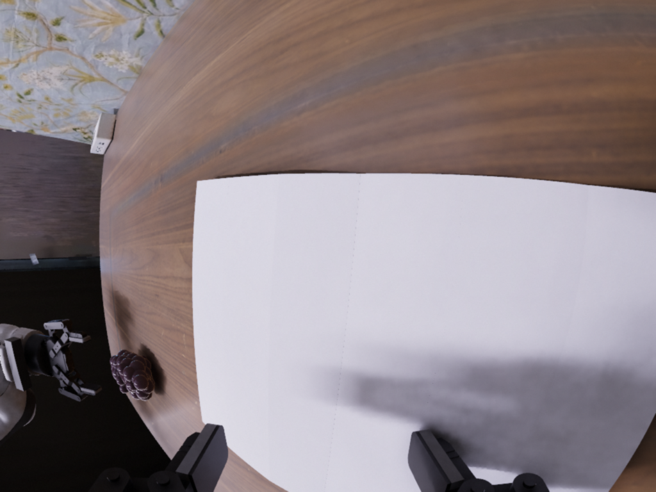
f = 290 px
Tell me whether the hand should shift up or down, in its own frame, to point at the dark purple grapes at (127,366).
down
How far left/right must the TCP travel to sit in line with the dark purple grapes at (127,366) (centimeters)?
left: 26.5 cm
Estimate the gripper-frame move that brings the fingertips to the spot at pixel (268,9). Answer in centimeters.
left: 4.2 cm, up: 27.3 cm, forward: 6.8 cm
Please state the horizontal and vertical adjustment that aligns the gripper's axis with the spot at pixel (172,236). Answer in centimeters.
left: 15.3 cm, up: 9.4 cm
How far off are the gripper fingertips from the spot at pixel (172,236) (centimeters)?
23.8 cm
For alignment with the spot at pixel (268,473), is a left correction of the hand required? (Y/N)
Y
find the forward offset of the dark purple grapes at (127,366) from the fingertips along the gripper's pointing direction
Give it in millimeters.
192 mm
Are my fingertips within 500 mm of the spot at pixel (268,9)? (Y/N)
Y
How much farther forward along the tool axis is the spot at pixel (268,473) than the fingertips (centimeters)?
5.2 cm
